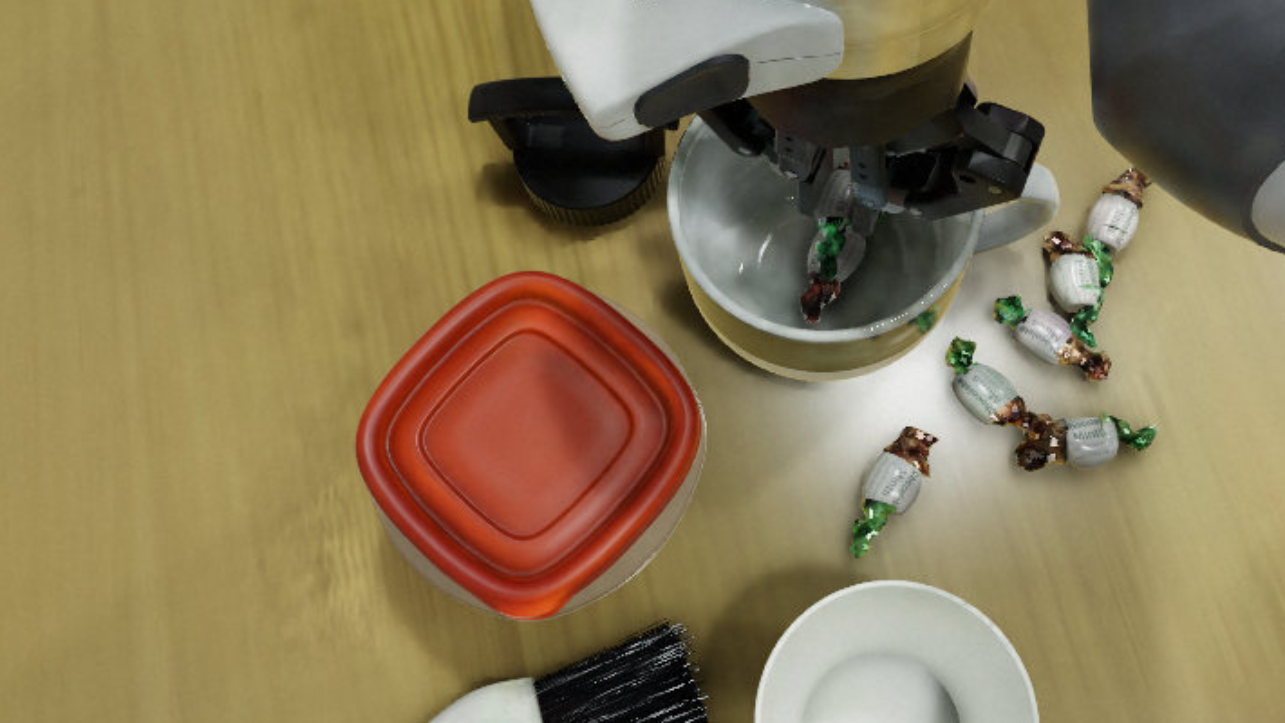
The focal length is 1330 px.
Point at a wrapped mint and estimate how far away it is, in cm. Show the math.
Pixel: (828, 215)
Opposite edges: (831, 281), (836, 164)
Size in pixels = √((836 - 831)² + (281 - 164)²) = 117 px
Real size ≈ 4.8 cm
Distance from the camera = focal length · real size / size in pixels = 1330 · 4.8 / 117 = 54.6 cm
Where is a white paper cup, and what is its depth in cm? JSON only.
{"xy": [915, 711], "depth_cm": 50.9}
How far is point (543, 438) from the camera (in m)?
0.492
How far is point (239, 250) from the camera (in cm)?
62.3
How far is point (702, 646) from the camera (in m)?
0.538
